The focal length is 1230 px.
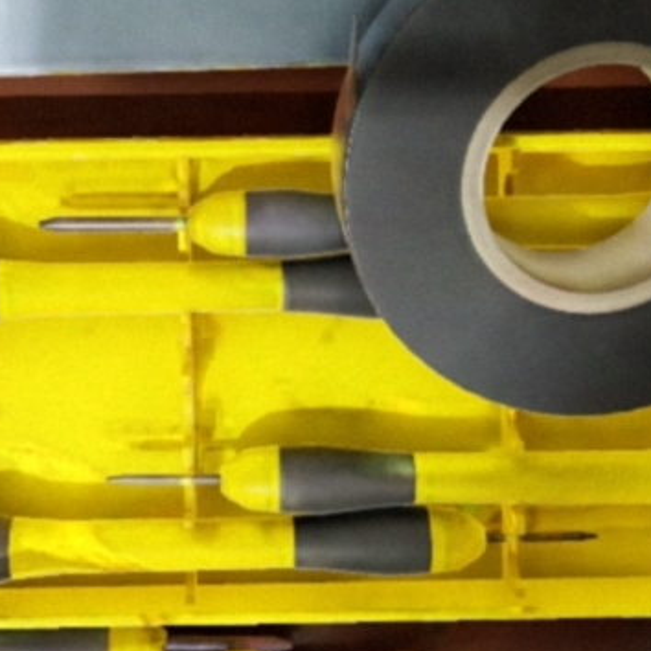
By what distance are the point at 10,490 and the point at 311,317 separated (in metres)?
0.059

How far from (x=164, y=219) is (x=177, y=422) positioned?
35 mm

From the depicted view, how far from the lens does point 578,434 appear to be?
8.41 inches

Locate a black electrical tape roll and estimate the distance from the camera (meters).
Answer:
[642,315], 0.181 meters

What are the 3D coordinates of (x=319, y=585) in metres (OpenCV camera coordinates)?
(-0.001, 0.044, 0.211)

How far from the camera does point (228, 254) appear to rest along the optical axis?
0.198 m

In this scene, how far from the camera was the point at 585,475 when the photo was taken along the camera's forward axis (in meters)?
0.202

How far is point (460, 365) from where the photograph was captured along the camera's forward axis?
0.182 m

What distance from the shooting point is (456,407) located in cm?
21.2

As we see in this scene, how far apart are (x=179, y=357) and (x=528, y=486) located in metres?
0.061

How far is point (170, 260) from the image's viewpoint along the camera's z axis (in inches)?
8.09

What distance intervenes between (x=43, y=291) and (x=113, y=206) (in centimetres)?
2.1

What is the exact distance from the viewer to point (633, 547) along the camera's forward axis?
216 mm

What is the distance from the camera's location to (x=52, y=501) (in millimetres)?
208

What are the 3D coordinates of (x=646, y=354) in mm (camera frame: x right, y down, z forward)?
(46, 4, 183)
